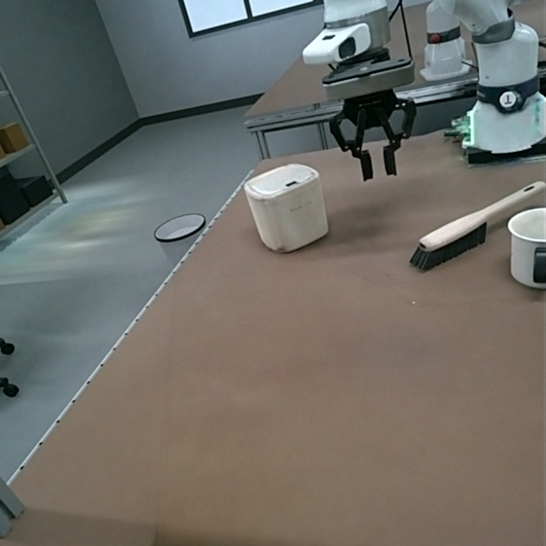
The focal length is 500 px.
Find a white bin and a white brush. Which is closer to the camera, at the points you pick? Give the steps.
White bin: at (281, 190), depth ≈ 91.8 cm
White brush: at (463, 237), depth ≈ 82.8 cm
Depths: 82.8 < 91.8
Answer: white brush
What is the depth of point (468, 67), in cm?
180.3
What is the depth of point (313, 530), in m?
0.496
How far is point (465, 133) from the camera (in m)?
1.212
